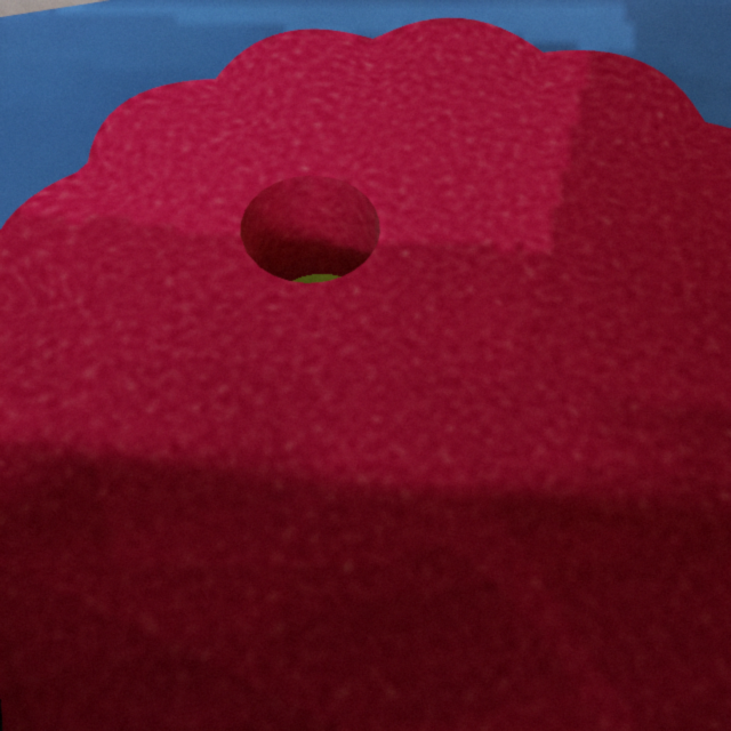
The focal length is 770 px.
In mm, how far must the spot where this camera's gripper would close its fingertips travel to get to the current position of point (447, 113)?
54

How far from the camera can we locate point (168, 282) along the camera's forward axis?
0.084 metres

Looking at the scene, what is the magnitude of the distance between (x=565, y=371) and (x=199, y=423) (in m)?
0.037

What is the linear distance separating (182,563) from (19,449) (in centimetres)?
2.0

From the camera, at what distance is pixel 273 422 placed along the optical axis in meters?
0.076

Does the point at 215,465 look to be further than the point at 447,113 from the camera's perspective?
No

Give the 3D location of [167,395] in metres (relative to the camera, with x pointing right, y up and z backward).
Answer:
(-0.020, -0.003, -0.078)

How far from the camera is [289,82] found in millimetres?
99

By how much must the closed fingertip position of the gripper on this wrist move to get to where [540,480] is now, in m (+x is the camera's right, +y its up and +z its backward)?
(0.011, 0.011, 0.022)

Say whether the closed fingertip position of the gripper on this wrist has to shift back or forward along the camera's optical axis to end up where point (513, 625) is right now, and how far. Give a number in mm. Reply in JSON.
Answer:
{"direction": "back", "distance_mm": 28}

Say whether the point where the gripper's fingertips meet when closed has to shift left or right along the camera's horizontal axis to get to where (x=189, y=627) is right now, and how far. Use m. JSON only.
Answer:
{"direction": "left", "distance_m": 0.021}

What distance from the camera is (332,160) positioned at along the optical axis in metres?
0.093

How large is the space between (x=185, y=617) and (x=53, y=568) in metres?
0.013

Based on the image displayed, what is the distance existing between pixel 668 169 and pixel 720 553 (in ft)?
0.150

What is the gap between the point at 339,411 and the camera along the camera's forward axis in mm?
77

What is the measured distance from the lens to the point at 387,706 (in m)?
0.064

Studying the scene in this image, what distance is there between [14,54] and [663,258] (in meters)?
0.168

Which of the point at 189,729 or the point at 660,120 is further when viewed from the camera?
the point at 660,120

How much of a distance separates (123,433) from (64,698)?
2.4 centimetres

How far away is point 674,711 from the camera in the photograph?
6.4cm

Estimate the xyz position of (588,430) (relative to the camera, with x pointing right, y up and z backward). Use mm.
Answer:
(22, -6, -76)

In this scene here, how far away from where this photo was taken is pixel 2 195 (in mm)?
167

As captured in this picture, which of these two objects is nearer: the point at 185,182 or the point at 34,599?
the point at 34,599

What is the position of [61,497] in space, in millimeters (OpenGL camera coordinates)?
(-29, -13, -73)

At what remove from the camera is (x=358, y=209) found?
0.307 feet
